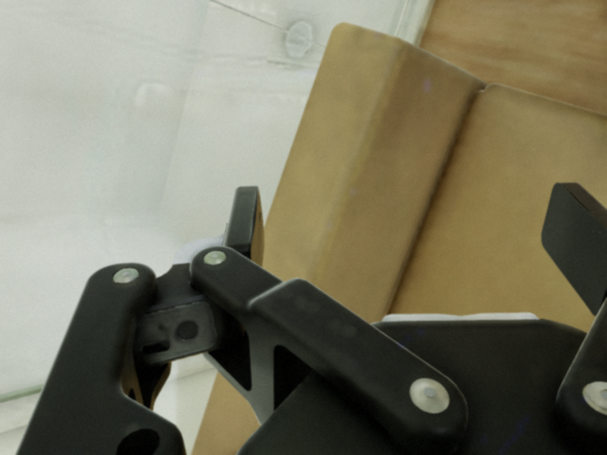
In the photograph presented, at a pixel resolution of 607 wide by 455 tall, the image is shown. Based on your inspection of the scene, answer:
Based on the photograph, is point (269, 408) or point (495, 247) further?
point (495, 247)

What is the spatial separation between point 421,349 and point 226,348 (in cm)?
4.9

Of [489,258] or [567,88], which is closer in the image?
[489,258]

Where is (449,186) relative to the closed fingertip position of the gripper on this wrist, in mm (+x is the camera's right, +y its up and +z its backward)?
(191, 51, -624)

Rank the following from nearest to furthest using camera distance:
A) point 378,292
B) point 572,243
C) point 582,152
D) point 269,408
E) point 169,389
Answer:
point 269,408, point 572,243, point 582,152, point 378,292, point 169,389

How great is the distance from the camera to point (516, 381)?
0.085 meters

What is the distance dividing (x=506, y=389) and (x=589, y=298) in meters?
0.067

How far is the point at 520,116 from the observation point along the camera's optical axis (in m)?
0.721

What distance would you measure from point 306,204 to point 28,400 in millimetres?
654

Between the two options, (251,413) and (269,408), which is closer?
(269,408)

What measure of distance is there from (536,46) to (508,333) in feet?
4.083

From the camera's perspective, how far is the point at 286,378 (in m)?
0.102

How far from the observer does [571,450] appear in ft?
0.242

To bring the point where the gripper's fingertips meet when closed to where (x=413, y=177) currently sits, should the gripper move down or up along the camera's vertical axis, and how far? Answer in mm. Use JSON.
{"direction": "up", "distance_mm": 62}

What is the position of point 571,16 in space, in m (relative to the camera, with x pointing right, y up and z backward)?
(0.574, 0.452, -1.117)

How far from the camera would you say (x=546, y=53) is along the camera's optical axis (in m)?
1.149

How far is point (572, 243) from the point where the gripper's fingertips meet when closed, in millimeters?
53

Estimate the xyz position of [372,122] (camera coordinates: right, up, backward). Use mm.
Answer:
(81, 124, -615)

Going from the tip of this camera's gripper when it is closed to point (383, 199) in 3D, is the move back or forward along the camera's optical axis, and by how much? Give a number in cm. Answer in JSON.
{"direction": "forward", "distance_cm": 54.8}

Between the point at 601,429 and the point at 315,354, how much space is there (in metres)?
0.041

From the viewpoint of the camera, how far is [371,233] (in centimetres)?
73.5

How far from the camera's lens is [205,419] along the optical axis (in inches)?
31.08

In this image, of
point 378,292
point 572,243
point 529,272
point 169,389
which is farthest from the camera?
point 169,389

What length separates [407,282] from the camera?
2.817 ft

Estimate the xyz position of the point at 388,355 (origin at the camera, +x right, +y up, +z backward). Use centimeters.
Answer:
(1.3, -2.0, -8.1)

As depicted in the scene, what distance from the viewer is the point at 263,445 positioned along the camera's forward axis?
0.249 ft
